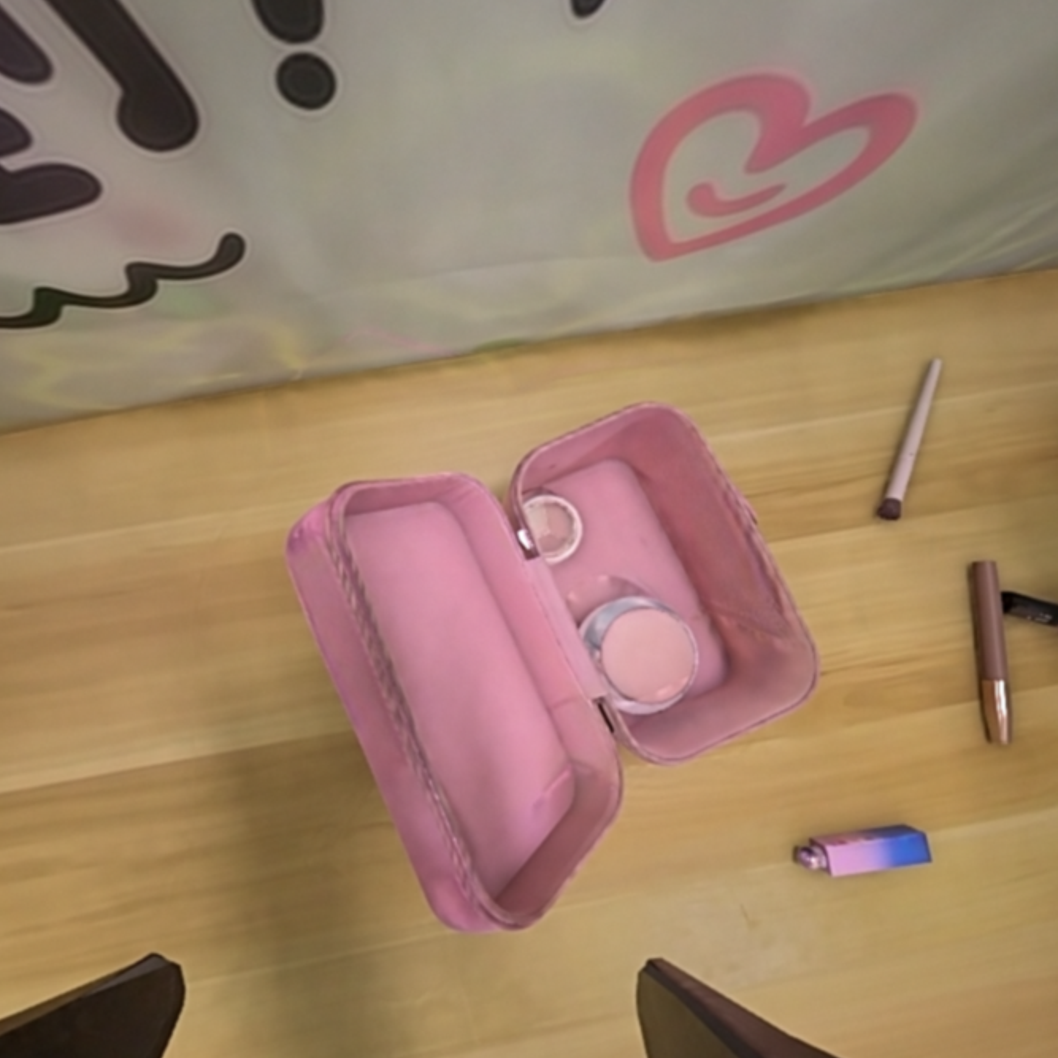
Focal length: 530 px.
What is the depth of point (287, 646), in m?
0.383
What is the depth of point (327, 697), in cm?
37.8
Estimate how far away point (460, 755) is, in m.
0.249
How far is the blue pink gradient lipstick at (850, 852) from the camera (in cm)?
34.2
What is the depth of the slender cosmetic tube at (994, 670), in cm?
37.1
